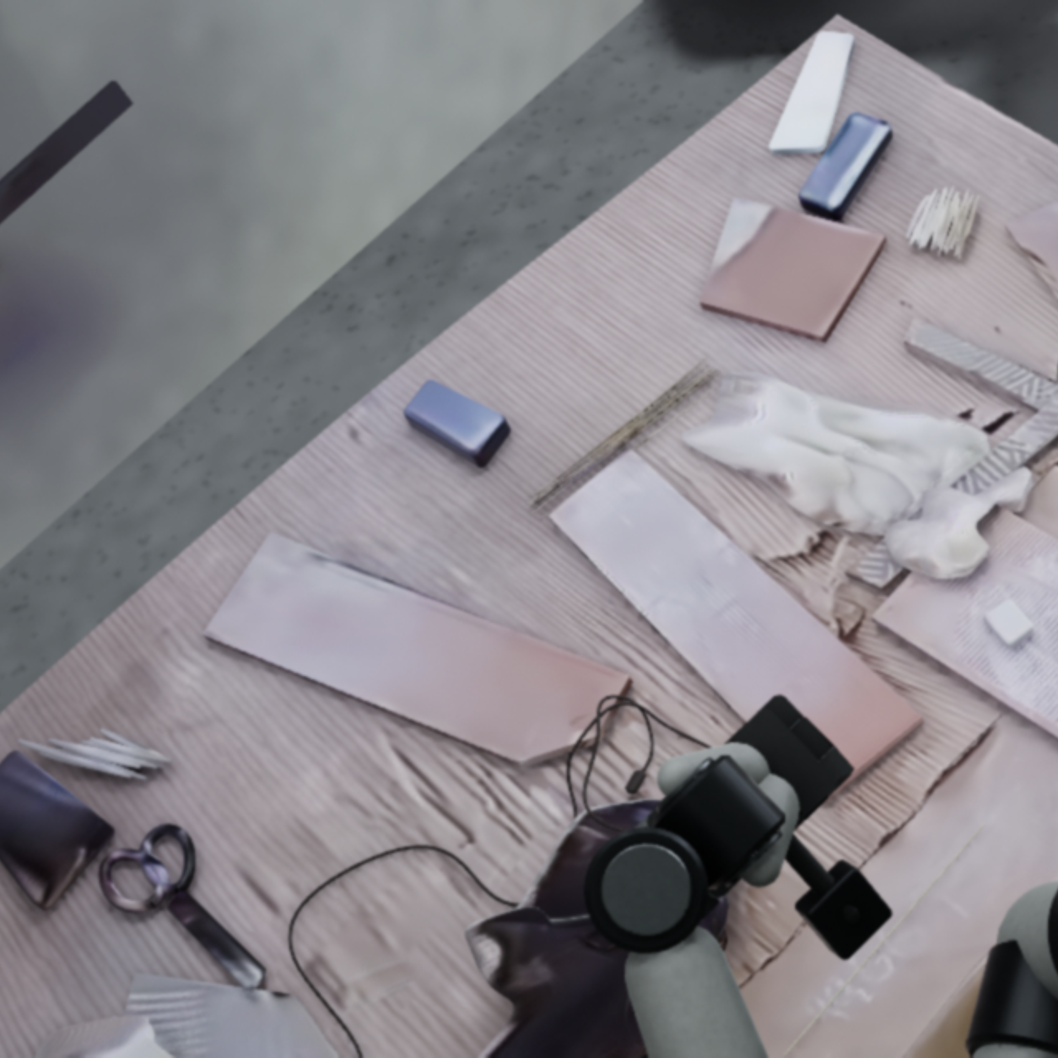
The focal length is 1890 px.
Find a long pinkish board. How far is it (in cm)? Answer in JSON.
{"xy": [848, 700], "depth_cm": 164.8}
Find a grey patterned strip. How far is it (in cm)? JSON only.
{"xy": [1022, 447], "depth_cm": 177.3}
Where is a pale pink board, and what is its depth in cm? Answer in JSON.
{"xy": [321, 607], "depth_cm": 189.1}
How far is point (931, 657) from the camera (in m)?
1.65
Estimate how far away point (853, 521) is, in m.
1.76
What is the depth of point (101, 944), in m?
1.74
